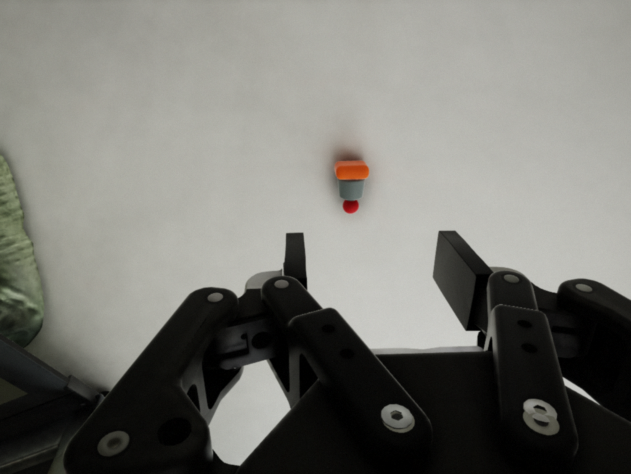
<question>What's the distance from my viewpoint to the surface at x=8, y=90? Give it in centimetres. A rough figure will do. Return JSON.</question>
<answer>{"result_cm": 23}</answer>
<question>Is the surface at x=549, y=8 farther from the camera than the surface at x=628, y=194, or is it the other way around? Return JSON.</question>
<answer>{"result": "surface at x=628, y=194"}</answer>
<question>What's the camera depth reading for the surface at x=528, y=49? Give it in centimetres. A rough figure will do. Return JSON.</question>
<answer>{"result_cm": 23}</answer>
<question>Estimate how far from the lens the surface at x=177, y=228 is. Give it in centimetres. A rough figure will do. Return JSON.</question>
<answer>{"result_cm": 27}</answer>
